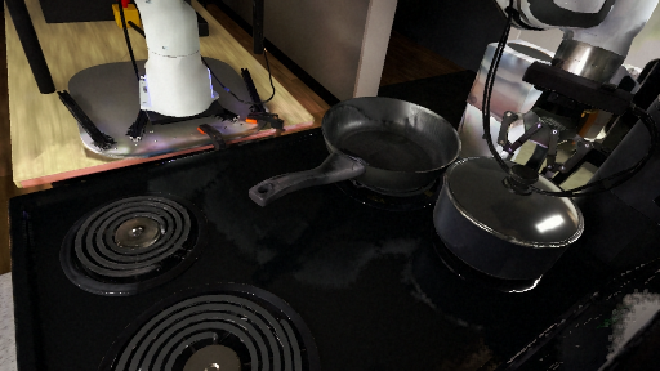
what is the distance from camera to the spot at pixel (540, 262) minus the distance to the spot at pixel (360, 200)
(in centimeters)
about -14.6 centimetres
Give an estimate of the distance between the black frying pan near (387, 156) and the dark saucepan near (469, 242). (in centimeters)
about 26.9 centimetres
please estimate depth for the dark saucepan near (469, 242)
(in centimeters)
about 53.1 centimetres
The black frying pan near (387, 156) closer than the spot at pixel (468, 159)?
nope
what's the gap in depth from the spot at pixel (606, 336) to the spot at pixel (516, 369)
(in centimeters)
about 5.4 centimetres
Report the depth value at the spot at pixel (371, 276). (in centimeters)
about 54.1 centimetres
